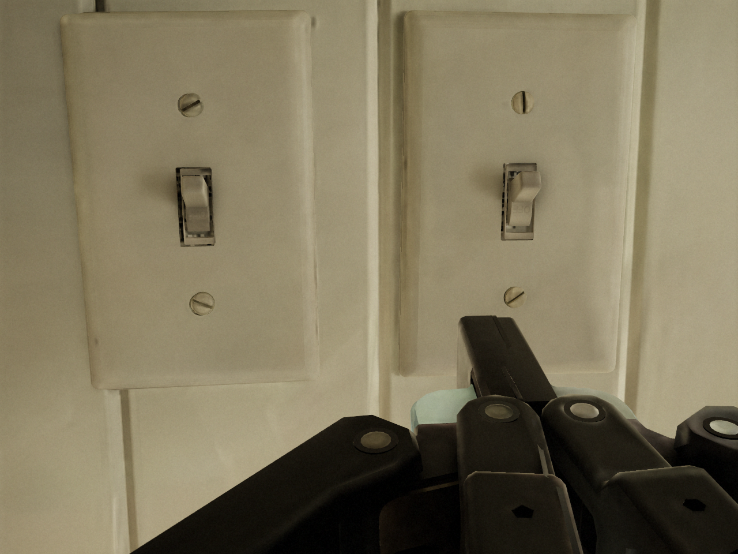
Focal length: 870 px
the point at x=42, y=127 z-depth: 25.8 cm
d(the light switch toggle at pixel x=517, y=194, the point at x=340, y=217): 5.5 cm
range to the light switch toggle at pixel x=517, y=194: 26.2 cm
